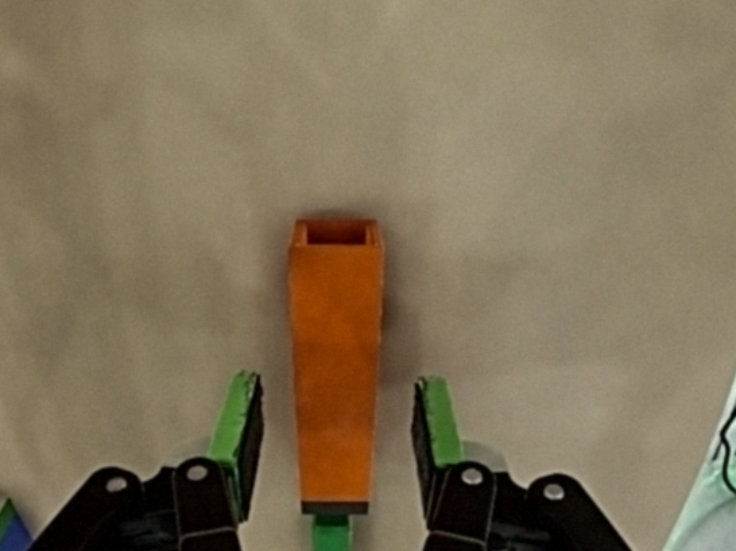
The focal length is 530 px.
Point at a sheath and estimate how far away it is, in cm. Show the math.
Location: (330, 309)
Edge pixels: (294, 367), (378, 367)
Size in pixels = 378 - 294 = 84 px
Physical size ≈ 2.4 cm
Distance = focal length · physical size / size in pixels = 530 · 2.4 / 84 = 15.1 cm
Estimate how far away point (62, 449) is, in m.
0.201
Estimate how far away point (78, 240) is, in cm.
15.7
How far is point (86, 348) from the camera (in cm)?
17.6
